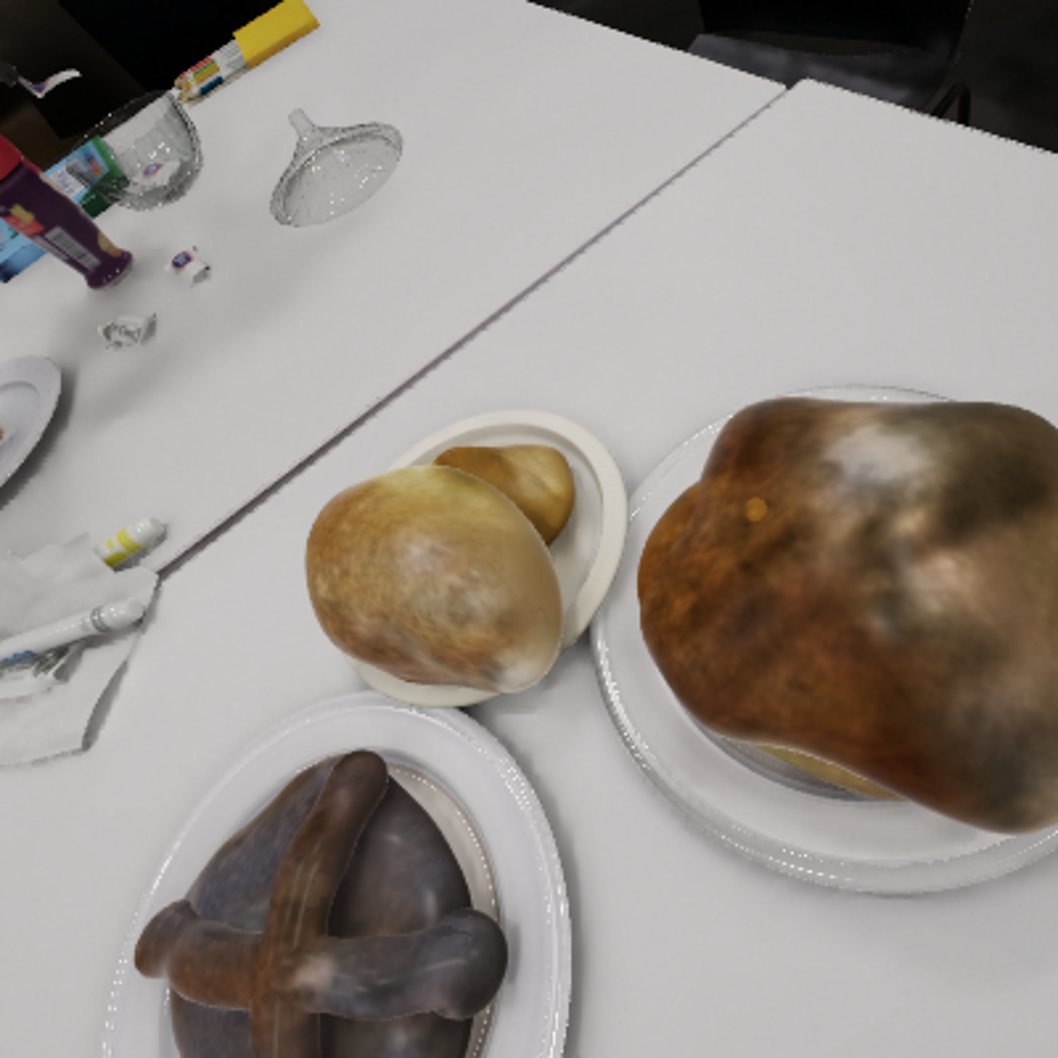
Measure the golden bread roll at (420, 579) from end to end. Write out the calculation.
Actual span ≈ 9.2 cm
Edge pixels: (306, 579), (558, 579)
Span in pixels = 558 - 306 = 252 px
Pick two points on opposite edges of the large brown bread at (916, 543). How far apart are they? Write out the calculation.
Actual span ≈ 9.5 cm
Edge pixels: (836, 766), (968, 402)
Span in pixels = sqrt((968 - 836)^2 + (766 - 402)^2) = 387 px
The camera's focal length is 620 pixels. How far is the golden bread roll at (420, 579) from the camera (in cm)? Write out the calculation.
Distance = focal length * actual span / span in pixels = 620 * 9.2 / 252 = 22.6 cm
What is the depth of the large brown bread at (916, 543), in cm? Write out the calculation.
Distance = focal length * actual span / span in pixels = 620 * 9.5 / 387 = 15.2 cm
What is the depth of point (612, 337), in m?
0.340
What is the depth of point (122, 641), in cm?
34.1
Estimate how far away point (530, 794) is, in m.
0.225
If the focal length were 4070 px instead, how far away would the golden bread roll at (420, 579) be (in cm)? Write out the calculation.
Distance = focal length * actual span / span in pixels = 4070 * 9.2 / 252 = 148.6 cm
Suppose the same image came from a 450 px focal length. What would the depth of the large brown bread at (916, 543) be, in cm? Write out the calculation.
Distance = focal length * actual span / span in pixels = 450 * 9.5 / 387 = 11.0 cm
